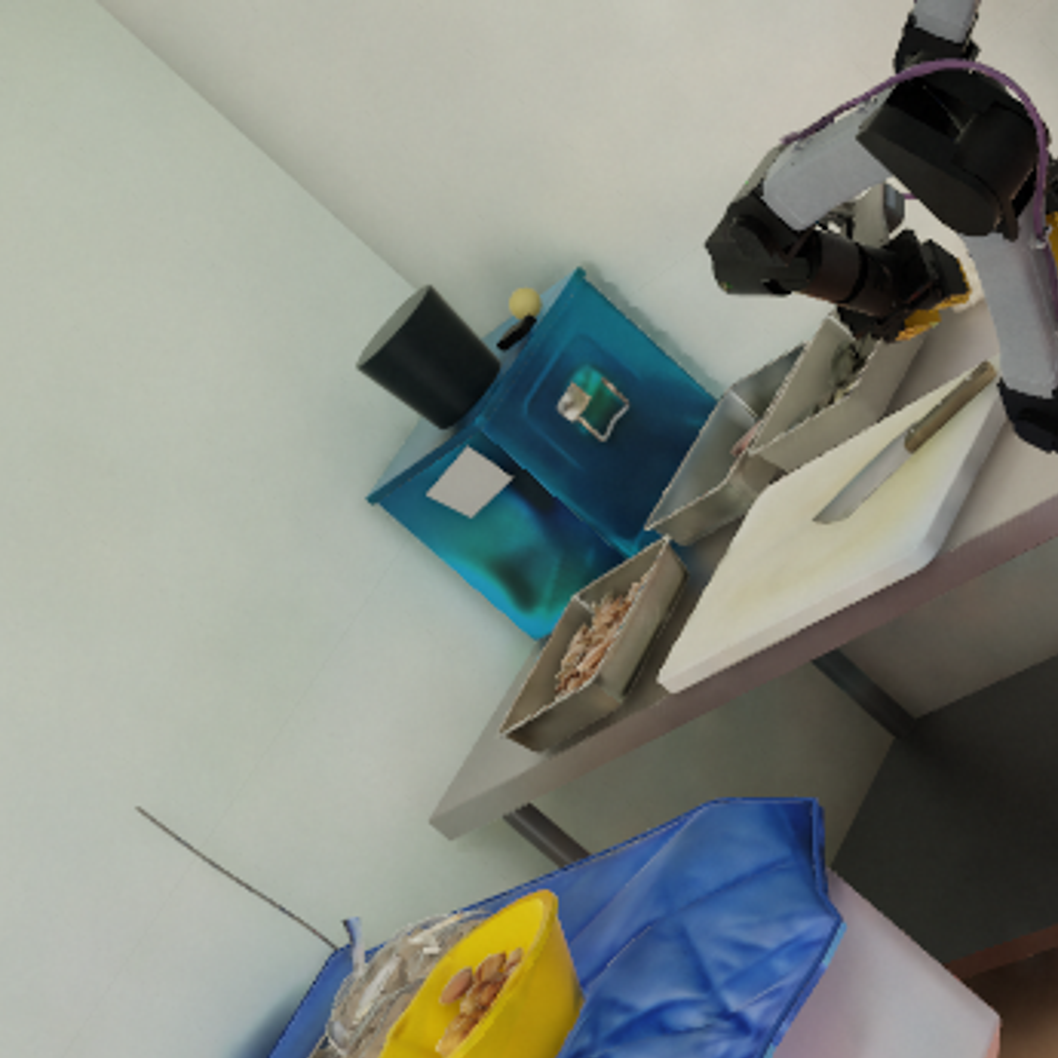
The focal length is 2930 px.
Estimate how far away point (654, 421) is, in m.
3.581
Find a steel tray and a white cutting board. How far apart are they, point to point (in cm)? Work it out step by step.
Steel tray: pixel (697, 513), depth: about 340.1 cm
White cutting board: pixel (765, 559), depth: about 312.4 cm
Gap across the image: about 9.2 cm
Depth gap = 340.1 - 312.4 = 27.7 cm
Straight-line distance = sqrt(gap across the image^2 + depth gap^2) = sqrt(9.2^2 + 27.7^2) = 29.2 cm
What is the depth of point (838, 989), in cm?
269.9
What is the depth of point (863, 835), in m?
3.812
